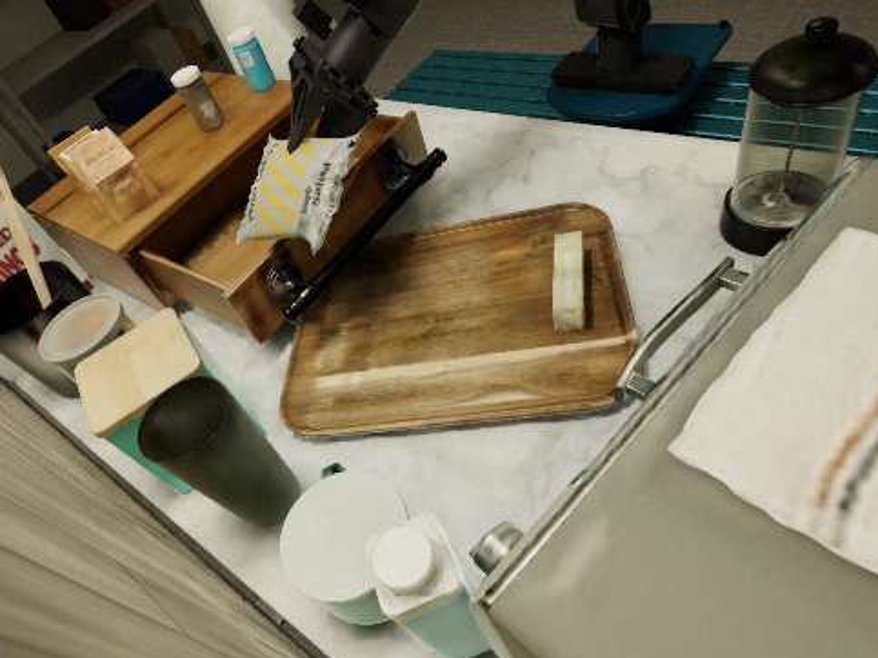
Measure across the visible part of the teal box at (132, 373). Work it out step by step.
True span ≈ 12.4 cm
Edges: (83, 405), (190, 337)
Apparent span = √((190 − 83)² + (405 − 337)²) = 127 px
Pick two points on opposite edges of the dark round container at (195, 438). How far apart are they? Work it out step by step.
True span ≈ 8.0 cm
Edges: (198, 491), (249, 415)
Apparent span = √((249 − 198)² + (491 − 415)²) = 92 px
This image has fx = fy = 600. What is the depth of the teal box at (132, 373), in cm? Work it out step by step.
Distance = focal length × true span ÷ apparent span = 600 × 12.4 ÷ 127 = 58.6 cm
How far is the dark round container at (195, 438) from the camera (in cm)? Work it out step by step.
Distance = focal length × true span ÷ apparent span = 600 × 8.0 ÷ 92 = 52.2 cm
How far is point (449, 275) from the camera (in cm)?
75.0
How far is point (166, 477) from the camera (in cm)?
64.0
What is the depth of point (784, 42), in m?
0.537
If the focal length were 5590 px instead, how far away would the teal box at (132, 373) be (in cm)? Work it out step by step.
Distance = focal length × true span ÷ apparent span = 5590 × 12.4 ÷ 127 = 545.8 cm
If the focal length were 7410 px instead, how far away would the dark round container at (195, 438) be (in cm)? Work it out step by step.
Distance = focal length × true span ÷ apparent span = 7410 × 8.0 ÷ 92 = 644.3 cm
